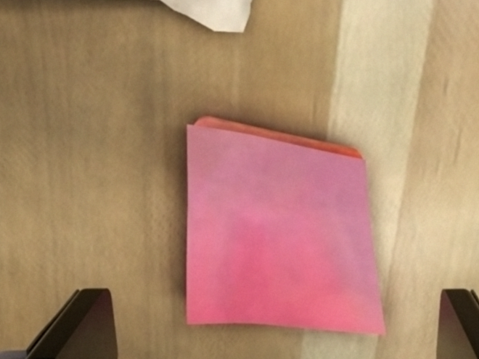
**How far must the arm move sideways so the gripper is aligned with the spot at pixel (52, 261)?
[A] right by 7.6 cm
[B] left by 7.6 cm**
B

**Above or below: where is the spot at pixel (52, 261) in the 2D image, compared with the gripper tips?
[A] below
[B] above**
B

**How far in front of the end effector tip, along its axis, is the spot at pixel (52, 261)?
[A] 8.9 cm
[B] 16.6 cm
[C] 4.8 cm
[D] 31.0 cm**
C

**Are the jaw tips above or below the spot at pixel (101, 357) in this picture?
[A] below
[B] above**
B

